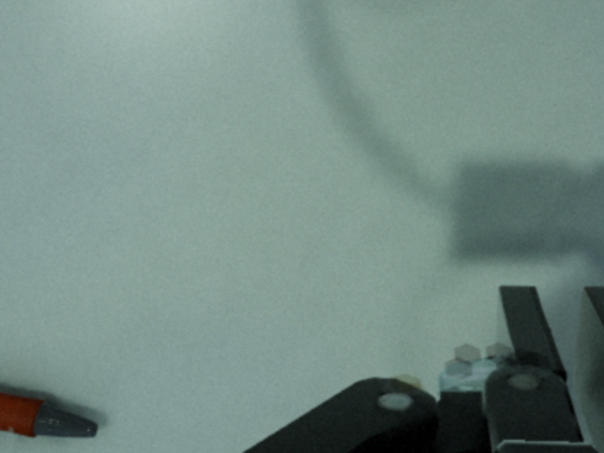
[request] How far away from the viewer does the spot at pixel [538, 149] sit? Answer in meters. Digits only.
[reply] 0.233
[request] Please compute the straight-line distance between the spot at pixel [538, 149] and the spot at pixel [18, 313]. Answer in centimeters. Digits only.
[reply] 15.4
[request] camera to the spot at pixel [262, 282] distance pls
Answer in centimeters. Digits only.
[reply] 25.2
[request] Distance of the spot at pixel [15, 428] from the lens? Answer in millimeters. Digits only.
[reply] 262
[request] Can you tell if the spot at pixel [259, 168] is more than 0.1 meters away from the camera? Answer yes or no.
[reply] yes
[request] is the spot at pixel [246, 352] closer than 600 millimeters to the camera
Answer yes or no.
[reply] yes
